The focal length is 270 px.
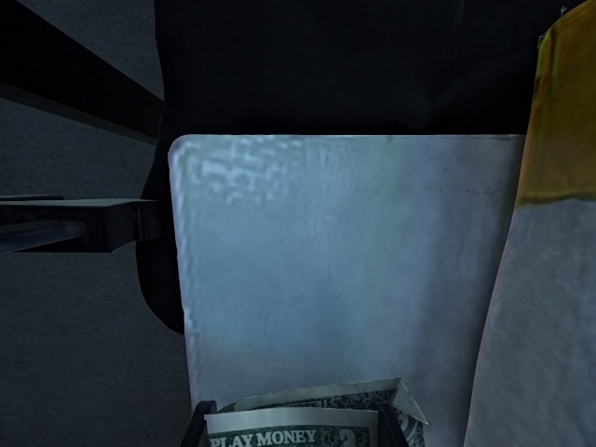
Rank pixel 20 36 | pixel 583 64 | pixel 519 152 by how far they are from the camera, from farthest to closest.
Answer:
1. pixel 20 36
2. pixel 519 152
3. pixel 583 64

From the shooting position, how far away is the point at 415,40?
0.126m

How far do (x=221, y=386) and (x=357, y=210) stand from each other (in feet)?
0.389

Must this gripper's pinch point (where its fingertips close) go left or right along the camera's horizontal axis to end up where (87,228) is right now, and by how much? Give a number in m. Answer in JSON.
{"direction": "left", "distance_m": 0.082}

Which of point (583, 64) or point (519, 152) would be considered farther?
point (519, 152)

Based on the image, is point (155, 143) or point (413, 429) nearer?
point (413, 429)

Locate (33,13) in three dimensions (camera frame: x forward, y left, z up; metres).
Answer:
(0.247, 0.246, 0.195)

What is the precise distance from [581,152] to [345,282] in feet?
0.329

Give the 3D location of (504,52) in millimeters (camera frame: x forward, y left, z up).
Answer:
(131, -101, 84)

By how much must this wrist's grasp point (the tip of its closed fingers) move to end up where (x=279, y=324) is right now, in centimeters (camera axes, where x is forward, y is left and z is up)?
(3.1, 0.8, 2.4)

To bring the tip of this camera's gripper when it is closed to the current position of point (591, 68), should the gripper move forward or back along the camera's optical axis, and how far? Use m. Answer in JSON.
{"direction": "back", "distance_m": 0.019}

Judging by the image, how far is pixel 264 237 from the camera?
0.129 metres

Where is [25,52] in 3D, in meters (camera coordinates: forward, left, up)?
(0.241, 0.247, 0.155)

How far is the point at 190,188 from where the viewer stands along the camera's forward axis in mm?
124

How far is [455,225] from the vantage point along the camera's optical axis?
0.427 ft

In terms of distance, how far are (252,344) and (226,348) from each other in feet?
0.046

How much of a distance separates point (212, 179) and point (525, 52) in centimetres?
16.2

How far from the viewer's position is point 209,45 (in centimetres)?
11.9

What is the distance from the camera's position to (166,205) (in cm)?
13.3

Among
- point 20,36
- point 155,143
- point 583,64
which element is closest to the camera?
point 583,64

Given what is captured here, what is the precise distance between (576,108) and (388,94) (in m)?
0.068

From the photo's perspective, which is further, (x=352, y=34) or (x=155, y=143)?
(x=155, y=143)

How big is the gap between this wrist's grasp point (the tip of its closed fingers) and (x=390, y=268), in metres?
0.076

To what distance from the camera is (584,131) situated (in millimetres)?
89

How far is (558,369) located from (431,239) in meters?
0.063

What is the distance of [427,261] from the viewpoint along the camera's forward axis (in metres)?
0.133

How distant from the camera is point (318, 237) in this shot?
13.0cm
